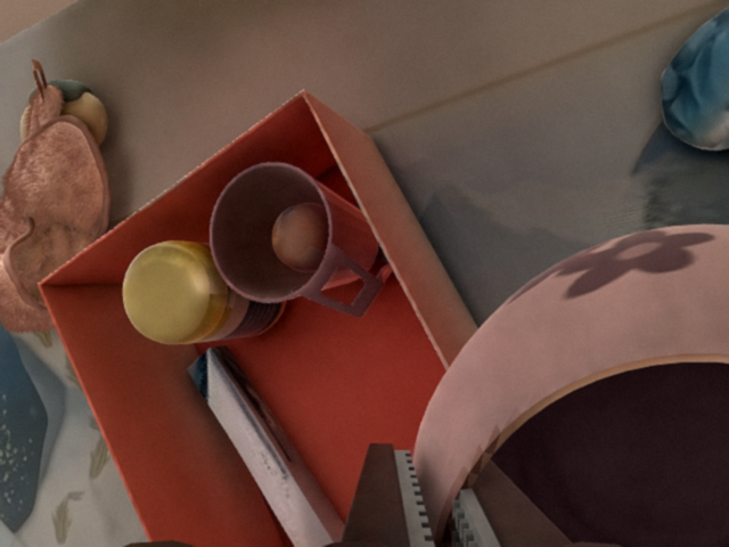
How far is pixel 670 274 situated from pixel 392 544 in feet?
0.221

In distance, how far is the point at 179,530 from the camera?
379 mm

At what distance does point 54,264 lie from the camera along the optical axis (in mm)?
492

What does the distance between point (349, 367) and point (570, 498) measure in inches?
10.14

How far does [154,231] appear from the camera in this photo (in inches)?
15.74

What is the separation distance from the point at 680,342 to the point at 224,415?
1.282ft

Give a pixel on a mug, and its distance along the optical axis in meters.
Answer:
(253, 252), 0.384 meters

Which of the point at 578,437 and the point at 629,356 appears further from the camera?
the point at 578,437

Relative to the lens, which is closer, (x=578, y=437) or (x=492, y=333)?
(x=492, y=333)

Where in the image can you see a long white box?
(224,377)

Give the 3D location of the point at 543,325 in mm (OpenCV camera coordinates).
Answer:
(32, 9, 112)

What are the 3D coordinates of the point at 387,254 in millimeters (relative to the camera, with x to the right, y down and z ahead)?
(11, -9, 309)

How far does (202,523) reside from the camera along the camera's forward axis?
0.396 m

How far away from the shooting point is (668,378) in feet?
0.573

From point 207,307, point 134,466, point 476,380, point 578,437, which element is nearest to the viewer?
point 476,380

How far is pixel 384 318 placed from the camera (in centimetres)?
42.3

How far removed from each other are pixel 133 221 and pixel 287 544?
9.68 inches

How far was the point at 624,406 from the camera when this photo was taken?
178mm

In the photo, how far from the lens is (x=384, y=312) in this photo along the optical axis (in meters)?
0.423
